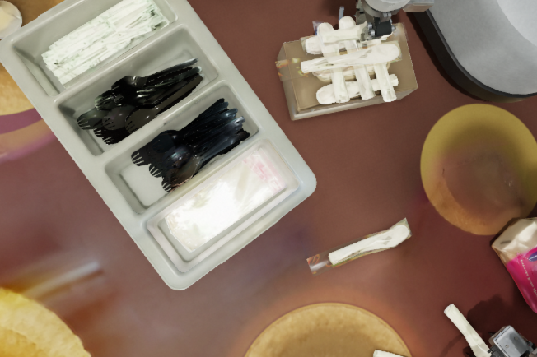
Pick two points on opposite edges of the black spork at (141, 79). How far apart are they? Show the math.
Actual size ~ 15.1 cm
Endpoints: (111, 88), (193, 64)
Size in pixels = sqrt((193 - 111)**2 + (88 - 64)**2) = 85 px
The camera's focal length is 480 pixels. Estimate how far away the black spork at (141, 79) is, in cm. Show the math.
Depth = focal length * actual size / size in pixels = 480 * 15.1 / 85 = 85.3 cm
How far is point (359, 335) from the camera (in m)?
0.913
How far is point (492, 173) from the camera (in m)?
0.983
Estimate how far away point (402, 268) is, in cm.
93.7
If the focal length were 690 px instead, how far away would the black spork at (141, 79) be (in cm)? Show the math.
Depth = focal length * actual size / size in pixels = 690 * 15.1 / 85 = 122.6 cm
